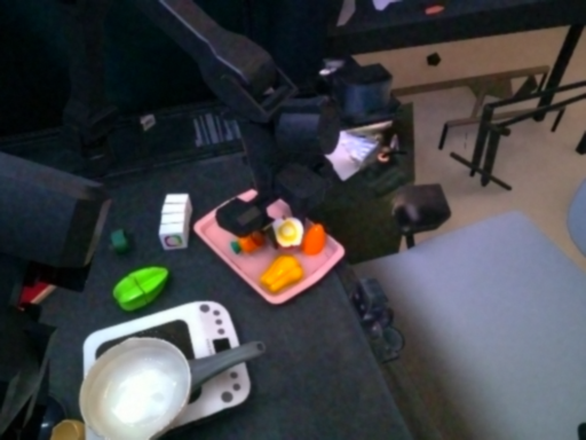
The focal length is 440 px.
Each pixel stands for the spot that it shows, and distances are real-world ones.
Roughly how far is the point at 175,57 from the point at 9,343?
864 millimetres

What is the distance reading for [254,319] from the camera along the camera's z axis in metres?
0.60

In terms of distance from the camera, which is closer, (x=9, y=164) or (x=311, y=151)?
(x=9, y=164)

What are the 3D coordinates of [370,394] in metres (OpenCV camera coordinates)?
(0.093, 0.209, 0.525)

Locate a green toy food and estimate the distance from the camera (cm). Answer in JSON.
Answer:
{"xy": [126, 288], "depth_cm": 59.4}

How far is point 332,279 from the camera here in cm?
64.8

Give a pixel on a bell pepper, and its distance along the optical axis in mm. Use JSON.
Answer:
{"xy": [291, 273], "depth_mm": 633}

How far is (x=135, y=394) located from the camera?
49.2 cm

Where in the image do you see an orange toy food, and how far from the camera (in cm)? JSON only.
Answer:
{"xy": [310, 240], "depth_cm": 67.0}

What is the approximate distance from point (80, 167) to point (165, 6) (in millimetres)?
468

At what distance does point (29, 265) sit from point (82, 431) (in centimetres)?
34.1

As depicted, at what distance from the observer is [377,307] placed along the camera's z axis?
0.56 meters

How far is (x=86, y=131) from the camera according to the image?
72.5 cm

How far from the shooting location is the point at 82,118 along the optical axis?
71.2 centimetres

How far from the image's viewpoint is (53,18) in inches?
32.89

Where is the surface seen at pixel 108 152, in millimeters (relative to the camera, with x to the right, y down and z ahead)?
(-342, -124, 810)

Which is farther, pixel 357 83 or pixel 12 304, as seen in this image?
pixel 357 83

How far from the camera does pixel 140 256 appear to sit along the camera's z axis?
0.69 metres

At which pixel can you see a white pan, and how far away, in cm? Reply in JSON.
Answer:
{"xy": [140, 389], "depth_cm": 49.7}

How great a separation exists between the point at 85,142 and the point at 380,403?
62.1cm

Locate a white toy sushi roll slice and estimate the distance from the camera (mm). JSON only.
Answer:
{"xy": [168, 237], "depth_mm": 677}

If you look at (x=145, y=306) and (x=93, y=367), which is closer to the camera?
(x=93, y=367)
